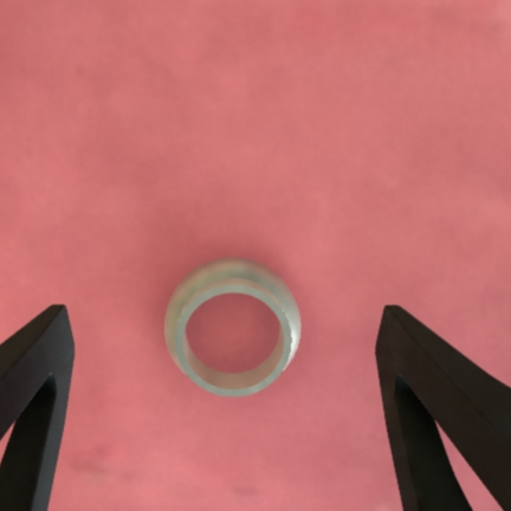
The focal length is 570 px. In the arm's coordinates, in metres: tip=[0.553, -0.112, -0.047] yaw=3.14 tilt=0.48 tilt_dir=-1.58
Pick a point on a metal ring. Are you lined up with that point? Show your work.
Metal ring: pixel (232, 270)
Going straight down, the gripper lands at: (224, 286)
Gap right in the picture ≈ 0.002 m
Gap up in the picture ≈ 0.006 m
Picture right, in the arm's axes = (cos(yaw), sin(yaw)) = (cos(3.14), sin(3.14)) = (-1.000, 0.002)
Picture up, in the arm's axes = (-sin(yaw), cos(yaw)) = (-0.002, -1.000)
Move = gap right × picture right + gap up × picture up = 0.002 × (-1.000, 0.002) + 0.006 × (-0.002, -1.000) = (-0.002, -0.006) m
Goal = tip + move = (0.553, -0.112) + (-0.002, -0.006) = (0.551, -0.118) m
Distance to move = √((-0.002)² + (-0.006)²) = 0.006 m
Lined up (within 0.02 m)? 0.006 < 0.02, so yes
